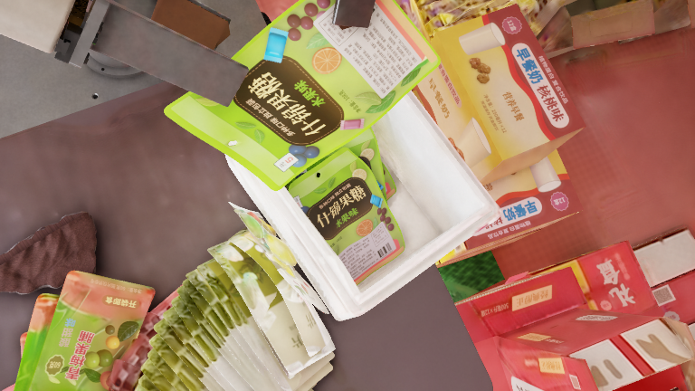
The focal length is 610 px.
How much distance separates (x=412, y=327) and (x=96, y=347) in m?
0.400

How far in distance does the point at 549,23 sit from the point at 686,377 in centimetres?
94.2

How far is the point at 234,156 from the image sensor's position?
449 millimetres

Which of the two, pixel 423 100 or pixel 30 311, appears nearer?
pixel 30 311

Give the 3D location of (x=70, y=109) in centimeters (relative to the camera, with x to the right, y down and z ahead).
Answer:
(-55.1, -17.2, 120.3)

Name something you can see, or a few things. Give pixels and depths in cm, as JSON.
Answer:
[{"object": "red carton", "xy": [540, 301], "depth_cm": 118.3}]

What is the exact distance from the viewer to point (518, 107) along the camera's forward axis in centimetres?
107.9

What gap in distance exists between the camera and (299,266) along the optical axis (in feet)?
2.701

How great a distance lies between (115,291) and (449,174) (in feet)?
1.414

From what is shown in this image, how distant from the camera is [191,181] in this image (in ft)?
2.741

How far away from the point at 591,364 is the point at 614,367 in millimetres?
31

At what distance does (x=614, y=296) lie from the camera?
1401 millimetres

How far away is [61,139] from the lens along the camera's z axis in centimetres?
82.9

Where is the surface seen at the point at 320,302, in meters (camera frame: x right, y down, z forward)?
(-0.035, 0.139, 0.785)

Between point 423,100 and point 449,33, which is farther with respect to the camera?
point 423,100

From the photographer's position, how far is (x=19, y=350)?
2.475 feet

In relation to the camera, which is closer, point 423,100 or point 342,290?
point 342,290

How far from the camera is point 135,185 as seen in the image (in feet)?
2.705
